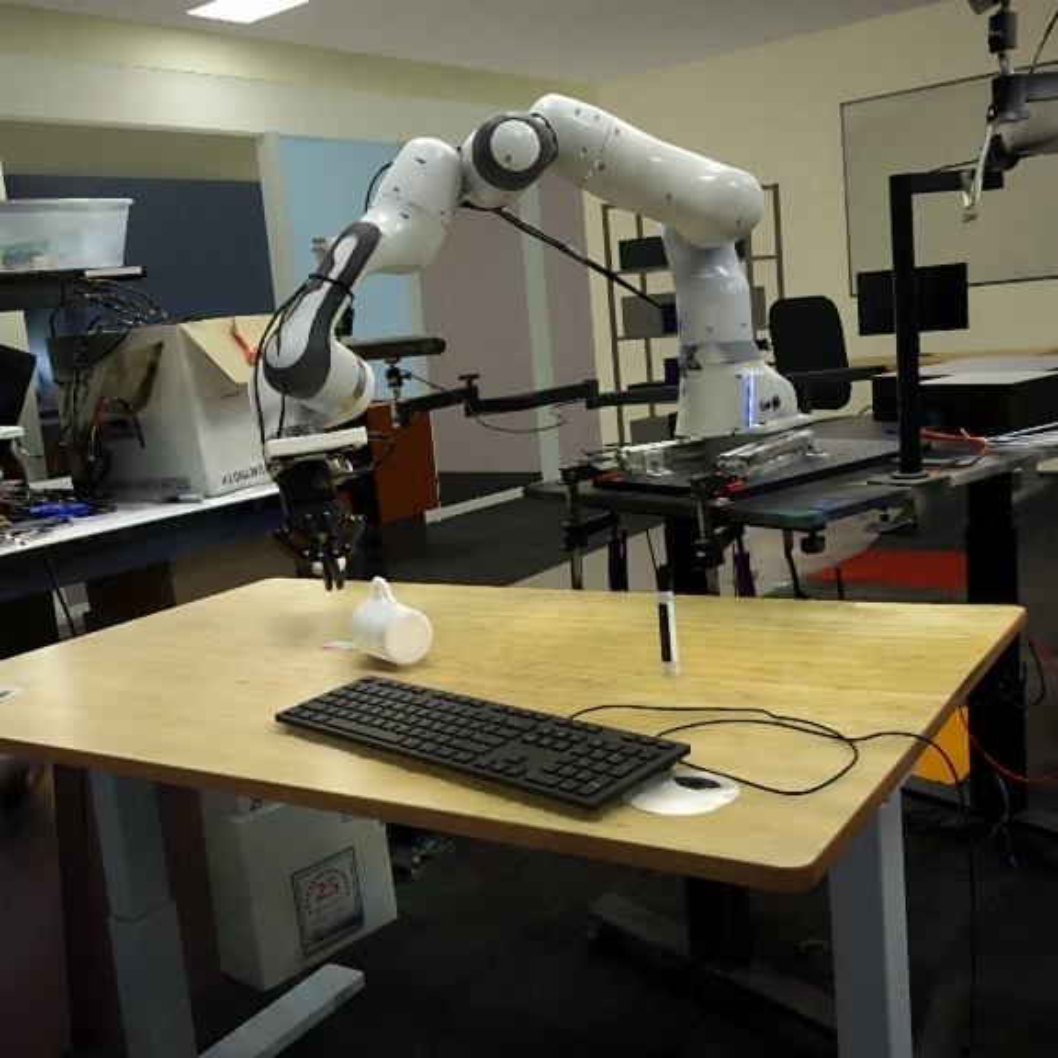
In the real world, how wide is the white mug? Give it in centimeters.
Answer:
6.8 centimeters
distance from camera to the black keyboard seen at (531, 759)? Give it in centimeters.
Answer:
106.4 centimeters
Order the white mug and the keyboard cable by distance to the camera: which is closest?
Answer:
the keyboard cable
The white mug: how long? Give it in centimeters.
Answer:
10.3 centimeters
